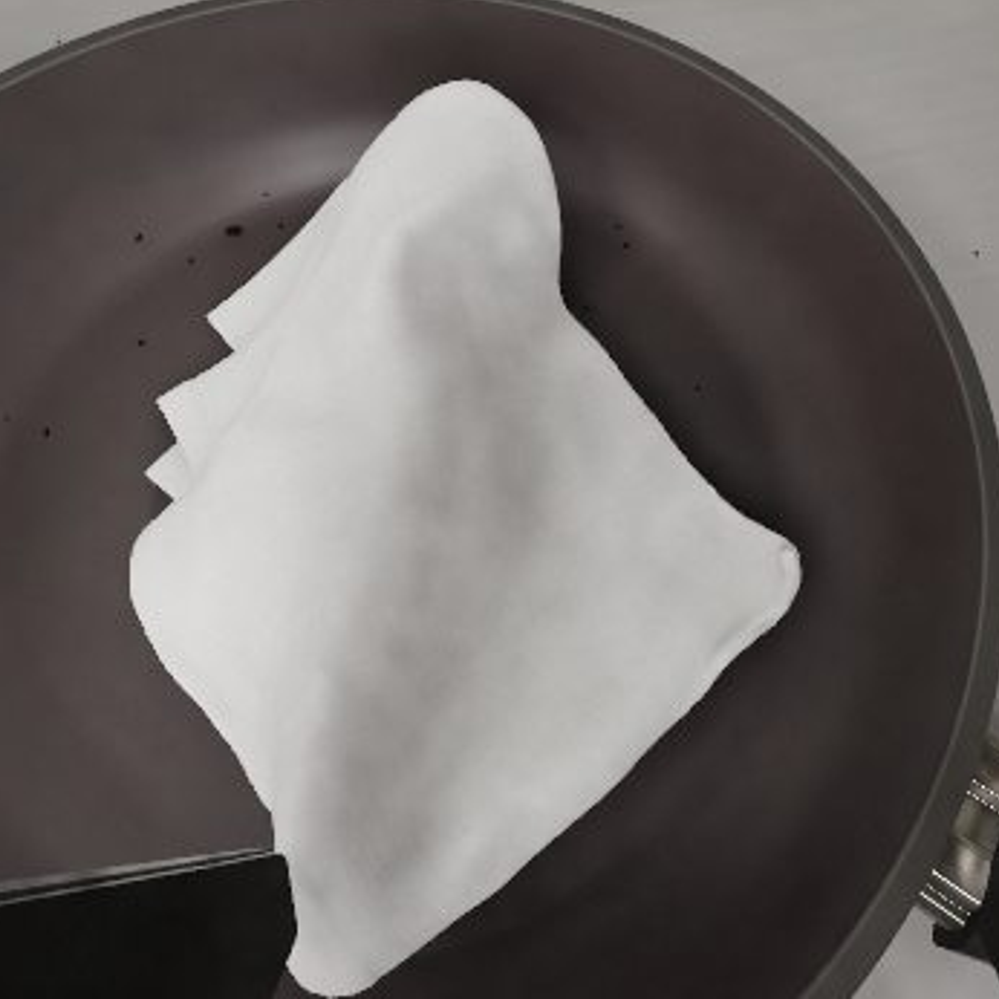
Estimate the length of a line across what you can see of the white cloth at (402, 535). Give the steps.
Physical span ≈ 13.8 cm
Edge pixels: (173, 678), (635, 392)
Span in pixels = √((635 − 173)² + (678 − 392)²) = 543 px
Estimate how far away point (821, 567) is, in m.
0.235
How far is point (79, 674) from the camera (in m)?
0.216
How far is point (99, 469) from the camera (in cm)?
24.1
